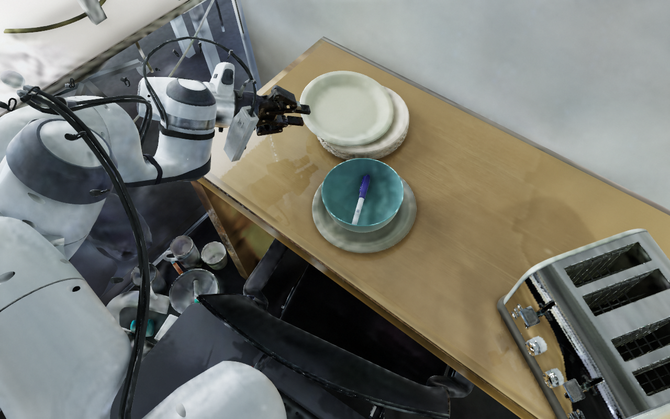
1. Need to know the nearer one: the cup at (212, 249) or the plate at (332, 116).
The plate
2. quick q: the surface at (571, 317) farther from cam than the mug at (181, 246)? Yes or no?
No
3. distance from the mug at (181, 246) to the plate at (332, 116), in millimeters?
987 mm
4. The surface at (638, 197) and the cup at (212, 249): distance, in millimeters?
1431 mm
